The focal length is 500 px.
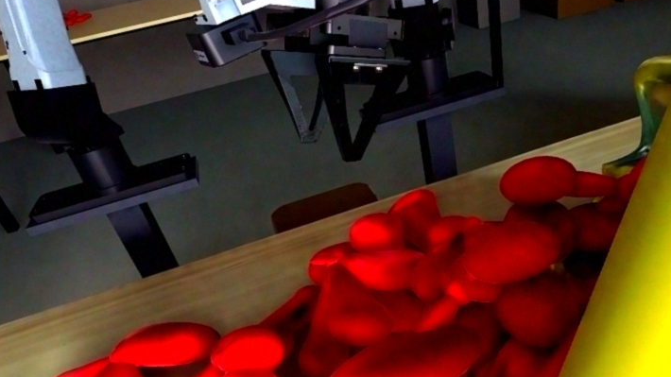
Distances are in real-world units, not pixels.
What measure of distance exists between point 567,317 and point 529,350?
0.101ft

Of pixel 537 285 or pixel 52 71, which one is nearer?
pixel 537 285

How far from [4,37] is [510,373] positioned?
0.63 metres

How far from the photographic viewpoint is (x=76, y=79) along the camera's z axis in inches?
24.48

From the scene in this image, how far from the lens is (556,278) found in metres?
0.25

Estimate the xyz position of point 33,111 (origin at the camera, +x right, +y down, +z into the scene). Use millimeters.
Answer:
(-337, -86, 612)

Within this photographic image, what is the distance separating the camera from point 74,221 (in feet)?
2.21

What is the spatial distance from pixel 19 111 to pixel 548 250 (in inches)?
24.33

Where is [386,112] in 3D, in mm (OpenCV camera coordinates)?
(75, -108, 719)

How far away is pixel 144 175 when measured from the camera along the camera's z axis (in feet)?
2.32

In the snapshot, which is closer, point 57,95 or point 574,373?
point 574,373

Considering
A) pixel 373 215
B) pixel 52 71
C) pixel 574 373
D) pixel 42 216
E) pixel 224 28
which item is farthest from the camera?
pixel 42 216

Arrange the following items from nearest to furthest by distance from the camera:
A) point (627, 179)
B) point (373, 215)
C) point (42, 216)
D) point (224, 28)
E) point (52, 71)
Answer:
point (627, 179)
point (224, 28)
point (373, 215)
point (52, 71)
point (42, 216)

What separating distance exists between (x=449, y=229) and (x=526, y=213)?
0.417 feet

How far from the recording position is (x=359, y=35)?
0.34 meters

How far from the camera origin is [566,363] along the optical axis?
10.6 centimetres

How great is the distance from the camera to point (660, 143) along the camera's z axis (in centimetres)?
9.6

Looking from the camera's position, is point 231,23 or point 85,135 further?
point 85,135

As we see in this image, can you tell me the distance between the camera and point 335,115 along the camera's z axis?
355 millimetres

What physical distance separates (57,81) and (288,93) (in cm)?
33.0

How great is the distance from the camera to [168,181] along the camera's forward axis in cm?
68.5

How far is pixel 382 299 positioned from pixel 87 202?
18.24 inches

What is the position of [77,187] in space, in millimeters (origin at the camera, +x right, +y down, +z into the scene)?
(-345, 0, 721)
